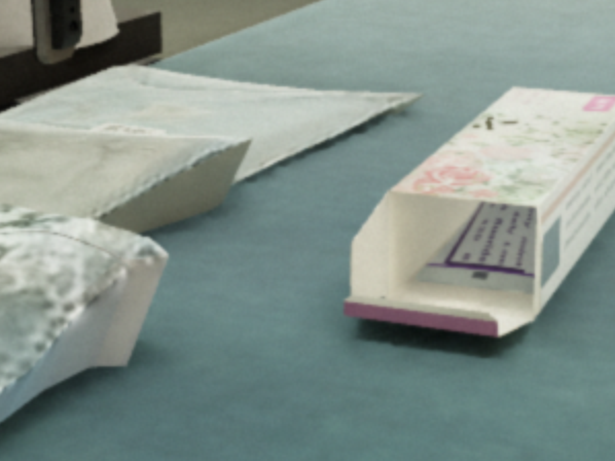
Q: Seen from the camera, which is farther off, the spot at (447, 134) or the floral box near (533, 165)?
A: The spot at (447, 134)
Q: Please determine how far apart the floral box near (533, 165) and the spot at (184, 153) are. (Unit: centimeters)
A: About 16.1 cm
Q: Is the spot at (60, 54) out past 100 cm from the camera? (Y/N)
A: N
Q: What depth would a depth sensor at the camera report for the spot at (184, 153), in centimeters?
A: About 75.3 cm
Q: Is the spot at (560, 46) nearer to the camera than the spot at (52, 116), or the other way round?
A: The spot at (52, 116)
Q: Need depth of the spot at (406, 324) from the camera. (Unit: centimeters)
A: About 63.9 cm
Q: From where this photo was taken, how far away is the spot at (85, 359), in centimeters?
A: About 59.0 cm
